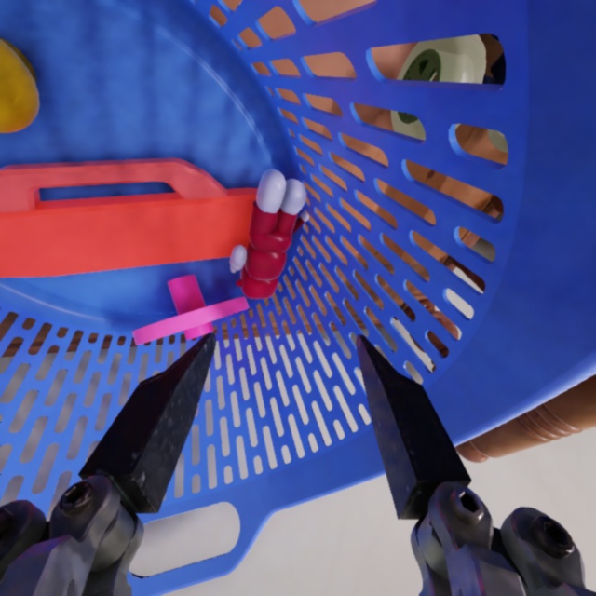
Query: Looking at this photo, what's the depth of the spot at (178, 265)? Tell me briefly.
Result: About 32.5 cm from the camera.
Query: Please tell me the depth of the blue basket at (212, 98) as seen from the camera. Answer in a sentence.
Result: It's about 21.2 cm away.
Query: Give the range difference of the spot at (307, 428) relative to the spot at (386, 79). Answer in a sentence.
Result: It's 19.8 cm farther away.
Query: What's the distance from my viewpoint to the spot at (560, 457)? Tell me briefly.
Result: Depth: 46.4 cm.
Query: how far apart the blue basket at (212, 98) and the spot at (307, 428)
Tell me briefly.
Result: About 32.5 cm, straight-line.
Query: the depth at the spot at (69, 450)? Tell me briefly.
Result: Estimated at 33.8 cm.
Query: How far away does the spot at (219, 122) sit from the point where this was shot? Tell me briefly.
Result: Looks like 22.5 cm.
